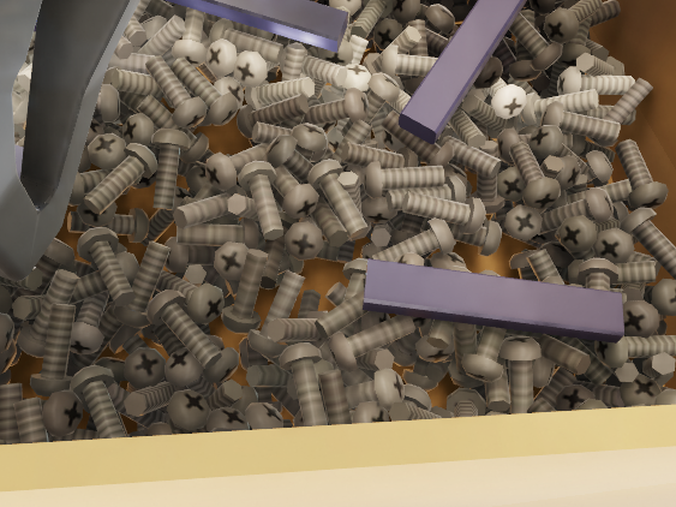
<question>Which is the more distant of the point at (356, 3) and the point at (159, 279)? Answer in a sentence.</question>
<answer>The point at (356, 3) sits farther back.</answer>
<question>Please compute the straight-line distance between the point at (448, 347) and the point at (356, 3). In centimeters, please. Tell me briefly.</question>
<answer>Estimated: 9.0 cm.</answer>
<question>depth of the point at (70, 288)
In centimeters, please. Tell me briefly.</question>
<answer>Somewhere near 12.7 cm.</answer>
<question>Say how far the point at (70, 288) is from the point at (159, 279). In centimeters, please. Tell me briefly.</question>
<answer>approx 1.8 cm</answer>
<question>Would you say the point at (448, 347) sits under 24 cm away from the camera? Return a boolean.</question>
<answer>True</answer>
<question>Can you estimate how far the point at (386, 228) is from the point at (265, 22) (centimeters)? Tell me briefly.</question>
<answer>Close to 5.4 cm.</answer>
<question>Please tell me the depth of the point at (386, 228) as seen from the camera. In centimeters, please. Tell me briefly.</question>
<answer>About 15.3 cm.</answer>
